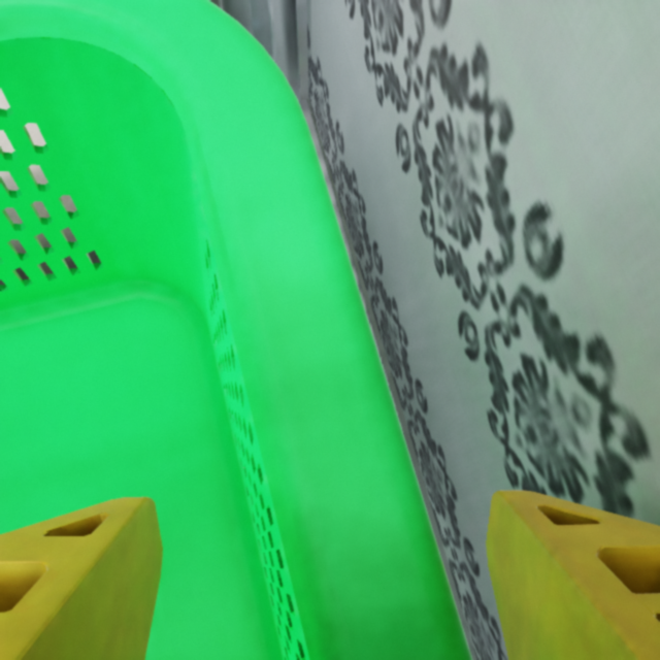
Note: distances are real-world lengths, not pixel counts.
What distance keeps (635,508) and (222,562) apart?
121 millimetres

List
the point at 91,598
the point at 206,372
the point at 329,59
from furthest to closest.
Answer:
the point at 329,59 > the point at 206,372 > the point at 91,598

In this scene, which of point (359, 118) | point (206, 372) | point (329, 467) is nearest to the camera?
point (329, 467)

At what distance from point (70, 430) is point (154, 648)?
68 mm

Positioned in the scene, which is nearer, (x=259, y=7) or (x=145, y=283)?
(x=145, y=283)

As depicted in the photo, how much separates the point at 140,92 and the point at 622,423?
11.4 centimetres

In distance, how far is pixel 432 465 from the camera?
0.815 ft

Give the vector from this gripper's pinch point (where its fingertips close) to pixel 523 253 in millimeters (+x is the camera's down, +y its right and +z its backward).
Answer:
(-44, 38, -23)

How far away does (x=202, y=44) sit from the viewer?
4.75 inches

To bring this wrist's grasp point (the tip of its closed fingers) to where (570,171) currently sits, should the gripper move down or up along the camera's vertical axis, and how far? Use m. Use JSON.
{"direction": "up", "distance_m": 0.053}

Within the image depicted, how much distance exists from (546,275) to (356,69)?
13.4cm

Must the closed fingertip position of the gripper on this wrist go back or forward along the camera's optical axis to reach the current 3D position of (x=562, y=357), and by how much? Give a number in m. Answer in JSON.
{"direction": "forward", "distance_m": 0.018}

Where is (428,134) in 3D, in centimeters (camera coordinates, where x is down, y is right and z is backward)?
(-5.0, 2.5, -15.8)

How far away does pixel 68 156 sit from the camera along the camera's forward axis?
6.14 inches

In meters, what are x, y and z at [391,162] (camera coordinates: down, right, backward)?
(-0.054, 0.020, -0.200)

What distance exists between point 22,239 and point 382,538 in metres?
0.139

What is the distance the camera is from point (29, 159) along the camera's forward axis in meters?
0.154

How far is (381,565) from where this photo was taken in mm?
92

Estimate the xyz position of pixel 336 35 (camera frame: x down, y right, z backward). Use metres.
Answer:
(-0.110, 0.003, -0.233)

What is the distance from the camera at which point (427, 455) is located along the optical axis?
25.3cm

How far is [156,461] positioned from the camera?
0.190 metres

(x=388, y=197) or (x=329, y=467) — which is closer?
(x=329, y=467)

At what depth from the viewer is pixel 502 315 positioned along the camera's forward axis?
0.138 meters

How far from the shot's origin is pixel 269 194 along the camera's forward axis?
0.111 metres

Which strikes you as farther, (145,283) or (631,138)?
(145,283)

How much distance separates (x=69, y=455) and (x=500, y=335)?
0.134 metres

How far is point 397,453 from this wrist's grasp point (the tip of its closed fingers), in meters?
0.014
